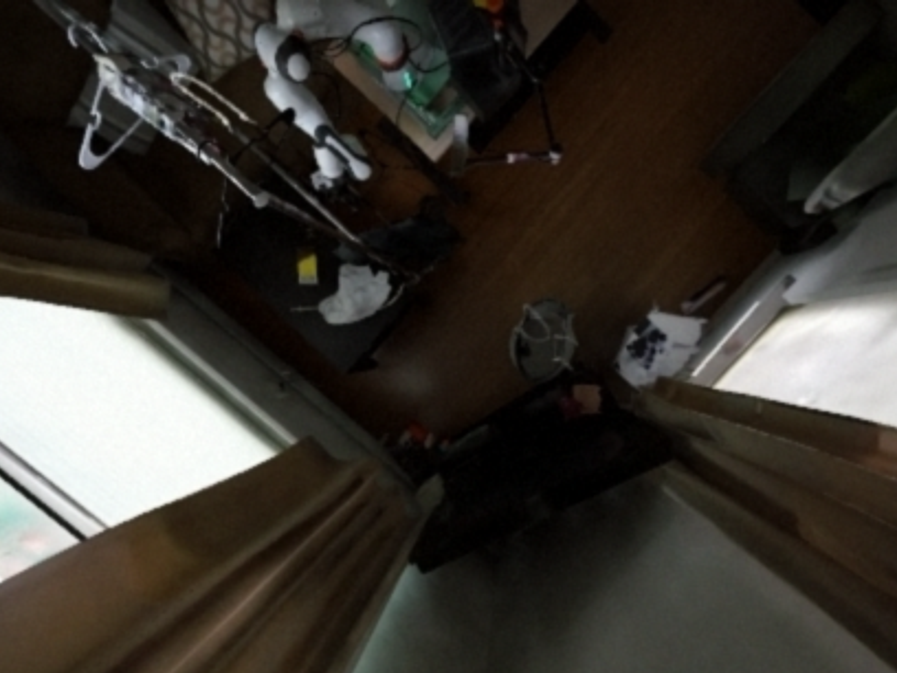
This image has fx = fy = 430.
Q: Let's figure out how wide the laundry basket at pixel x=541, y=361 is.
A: Roughly 0.33 m.
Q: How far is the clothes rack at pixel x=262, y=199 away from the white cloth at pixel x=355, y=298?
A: Roughly 1.15 m.
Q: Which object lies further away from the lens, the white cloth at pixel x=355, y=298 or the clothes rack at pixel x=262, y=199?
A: The white cloth.
